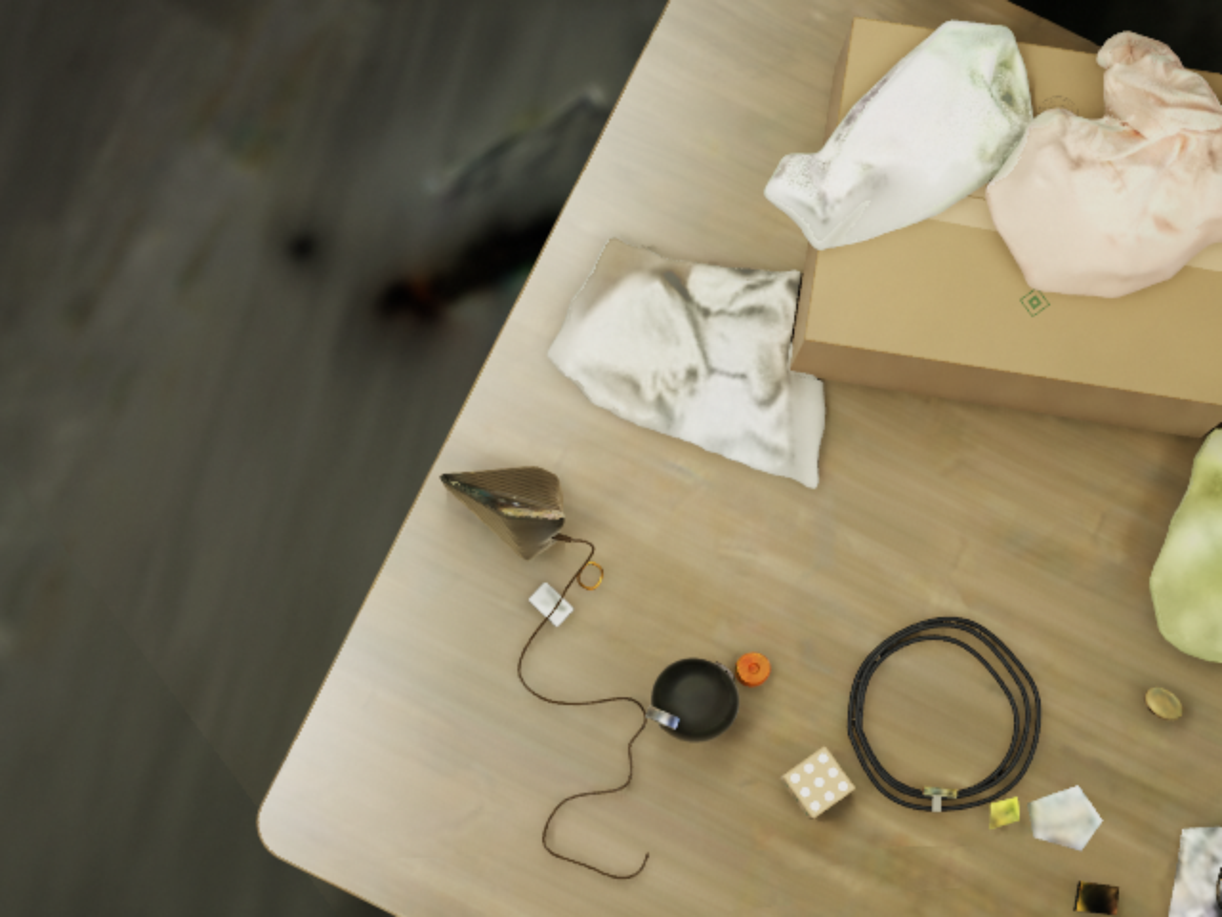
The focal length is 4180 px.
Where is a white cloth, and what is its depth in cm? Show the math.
Location: (631, 339)
Edge pixels: (575, 295), (822, 387)
Apparent size = √((822 − 575)² + (387 − 295)²) = 264 px
Real size ≈ 29.1 cm
Depth = focal length × real size ÷ apparent size = 4180 × 29.1 ÷ 264 = 460.8 cm
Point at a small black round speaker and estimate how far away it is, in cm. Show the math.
Location: (705, 690)
Edge pixels: (653, 689), (738, 711)
Apparent size = √((738 − 653)² + (711 − 689)²) = 88 px
Real size ≈ 9.4 cm
Depth = focal length × real size ÷ apparent size = 4180 × 9.4 ÷ 88 = 446.5 cm
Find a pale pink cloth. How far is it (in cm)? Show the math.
Location: (1138, 191)
Edge pixels: (1028, 284), (1212, 91)
Apparent size = √((1212 − 1028)² + (284 − 91)²) = 267 px
Real size ≈ 27.8 cm
Depth = focal length × real size ÷ apparent size = 4180 × 27.8 ÷ 267 = 435.2 cm
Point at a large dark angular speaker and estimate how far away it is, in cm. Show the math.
Location: (537, 497)
Edge pixels: (501, 468), (508, 546)
Apparent size = √((508 − 501)² + (546 − 468)²) = 78 px
Real size ≈ 8.5 cm
Depth = focal length × real size ÷ apparent size = 4180 × 8.5 ÷ 78 = 455.5 cm
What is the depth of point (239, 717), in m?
5.287
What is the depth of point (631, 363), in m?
4.595
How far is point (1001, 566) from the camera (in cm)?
460.5
